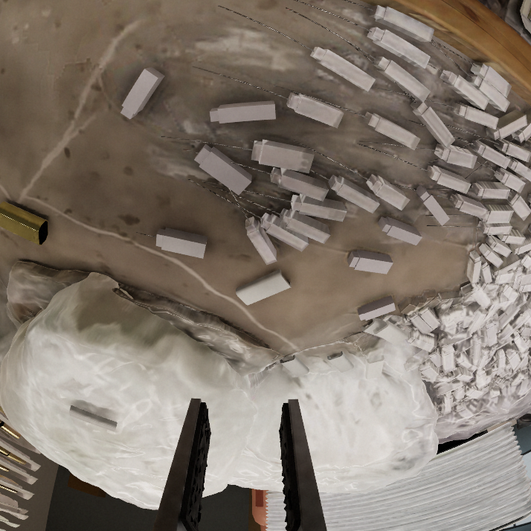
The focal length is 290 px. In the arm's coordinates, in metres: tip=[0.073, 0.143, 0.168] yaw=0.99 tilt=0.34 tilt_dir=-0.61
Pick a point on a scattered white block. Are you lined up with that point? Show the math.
Scattered white block: at (344, 187)
Spot straight below the gripper: (249, 278)
Offset right in the picture ~ 0.044 m
Offset up in the picture ~ 0.067 m
Picture right, in the arm's axes = (cos(yaw), sin(yaw)) = (cos(0.99), sin(0.99)) = (0.549, 0.836)
Picture up, in the arm's axes = (-sin(yaw), cos(yaw)) = (-0.836, 0.549)
Move = offset right * picture right + offset up * picture up = 0.044 * (0.549, 0.836) + 0.067 * (-0.836, 0.549) = (-0.032, 0.074) m
New position = tip + move = (0.073, 0.143) + (-0.032, 0.074) = (0.041, 0.217) m
Length of the move = sqrt((-0.032)**2 + 0.074**2) = 0.081 m
Lined up (within 0.02 m)? 0.081 >= 0.02, so no
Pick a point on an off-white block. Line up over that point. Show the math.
Off-white block: at (260, 292)
Spot straight below the gripper: (249, 278)
Offset right in the picture ~ 0.007 m
Offset up in the picture ~ -0.007 m
Picture right, in the arm's axes = (cos(yaw), sin(yaw)) = (cos(0.99), sin(0.99)) = (0.549, 0.836)
Picture up, in the arm's axes = (-sin(yaw), cos(yaw)) = (-0.836, 0.549)
Move = offset right * picture right + offset up * picture up = 0.007 * (0.549, 0.836) + (-0.007) * (-0.836, 0.549) = (0.010, 0.002) m
New position = tip + move = (0.073, 0.143) + (0.010, 0.002) = (0.083, 0.145) m
Length of the move = sqrt(0.010**2 + 0.002**2) = 0.010 m
Lined up to begin with (within 0.02 m)? 0.010 < 0.02, so yes
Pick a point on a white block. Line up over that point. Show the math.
White block: at (516, 117)
Spot straight below the gripper: (249, 278)
Offset right in the picture ~ 0.139 m
Offset up in the picture ~ 0.116 m
Picture right, in the arm's axes = (cos(yaw), sin(yaw)) = (cos(0.99), sin(0.99)) = (0.549, 0.836)
Picture up, in the arm's axes = (-sin(yaw), cos(yaw)) = (-0.836, 0.549)
Move = offset right * picture right + offset up * picture up = 0.139 * (0.549, 0.836) + 0.116 * (-0.836, 0.549) = (-0.021, 0.180) m
New position = tip + move = (0.073, 0.143) + (-0.021, 0.180) = (0.052, 0.323) m
Length of the move = sqrt((-0.021)**2 + 0.180**2) = 0.181 m
Lined up to begin with (within 0.02 m)? 0.181 >= 0.02, so no
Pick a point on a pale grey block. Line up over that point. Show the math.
Pale grey block: at (266, 107)
Spot straight below the gripper: (249, 278)
Offset right in the picture ~ 0.008 m
Offset up in the picture ~ 0.102 m
Picture right, in the arm's axes = (cos(yaw), sin(yaw)) = (cos(0.99), sin(0.99)) = (0.549, 0.836)
Picture up, in the arm's axes = (-sin(yaw), cos(yaw)) = (-0.836, 0.549)
Move = offset right * picture right + offset up * picture up = 0.008 * (0.549, 0.836) + 0.102 * (-0.836, 0.549) = (-0.081, 0.063) m
New position = tip + move = (0.073, 0.143) + (-0.081, 0.063) = (-0.008, 0.206) m
Length of the move = sqrt((-0.081)**2 + 0.063**2) = 0.103 m
Lined up to begin with (within 0.02 m)? 0.103 >= 0.02, so no
